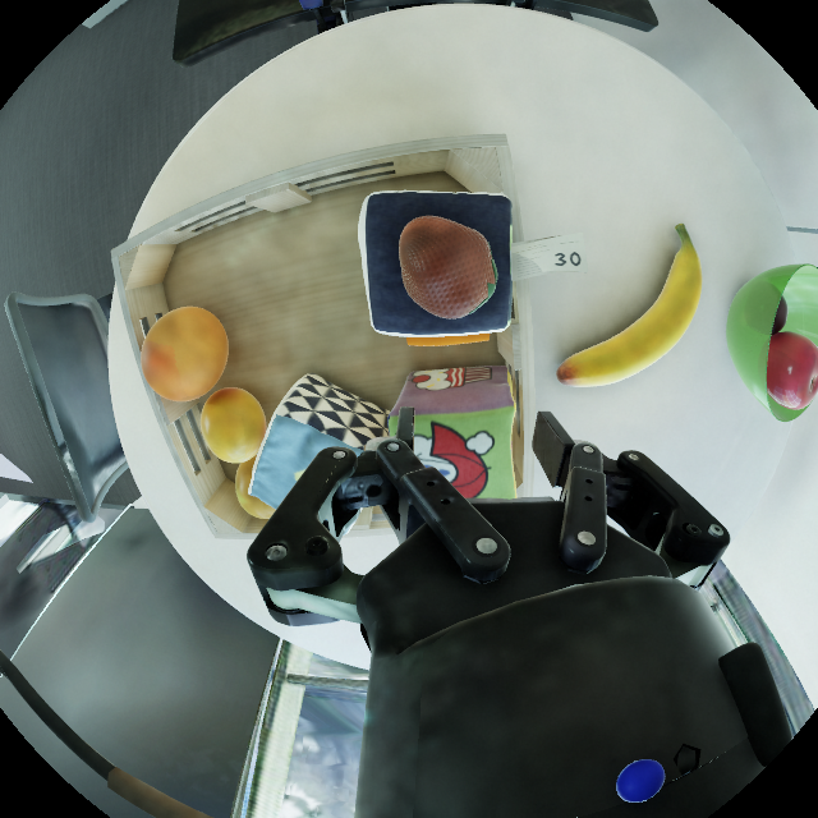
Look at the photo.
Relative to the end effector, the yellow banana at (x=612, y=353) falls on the right.
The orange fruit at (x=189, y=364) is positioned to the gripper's left.
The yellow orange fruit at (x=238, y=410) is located 0.177 metres from the end effector's fingertips.
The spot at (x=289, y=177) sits 0.183 metres from the gripper's fingertips.
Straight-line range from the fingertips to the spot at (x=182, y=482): 0.345 metres.
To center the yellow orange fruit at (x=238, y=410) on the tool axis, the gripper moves 0.165 metres left and 0.023 metres down.
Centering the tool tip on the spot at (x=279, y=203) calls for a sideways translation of 0.126 metres left.
